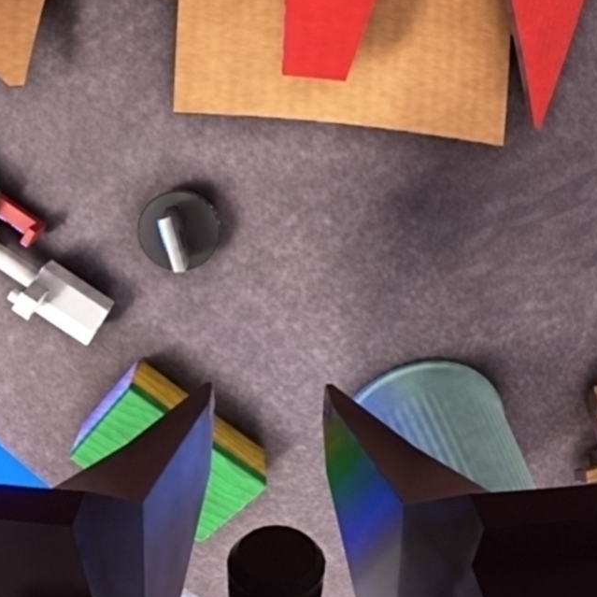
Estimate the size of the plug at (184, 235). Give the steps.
Real size ≈ 3.0 cm
Endpoints: (150, 201), (208, 259)
Size in pixels = √((208 − 150)² + (259 − 201)²) = 82 px
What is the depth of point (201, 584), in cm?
29.3
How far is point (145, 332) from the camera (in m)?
0.23
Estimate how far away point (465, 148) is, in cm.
20.2
